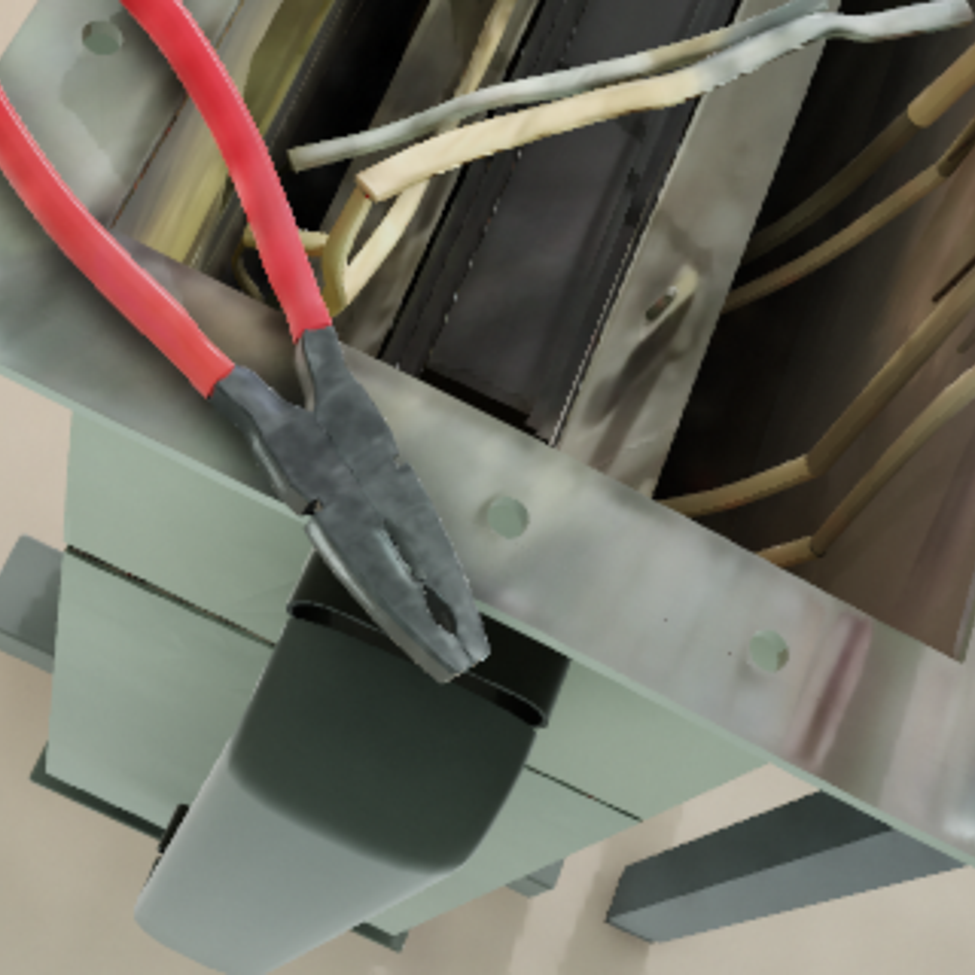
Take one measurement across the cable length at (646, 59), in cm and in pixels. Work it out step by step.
Physical size ≈ 17.8 cm
Endpoints: (356, 142), (828, 8)
Apparent size = √((828 − 356)² + (142 − 8)²) = 491 px
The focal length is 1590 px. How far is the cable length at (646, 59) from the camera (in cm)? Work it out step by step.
Depth = focal length × physical size / apparent size = 1590 × 17.8 / 491 = 57.6 cm
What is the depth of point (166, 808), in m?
1.028
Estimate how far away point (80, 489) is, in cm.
59.6
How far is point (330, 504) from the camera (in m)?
0.391
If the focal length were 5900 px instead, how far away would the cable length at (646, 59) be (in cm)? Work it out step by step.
Depth = focal length × physical size / apparent size = 5900 × 17.8 / 491 = 213.9 cm
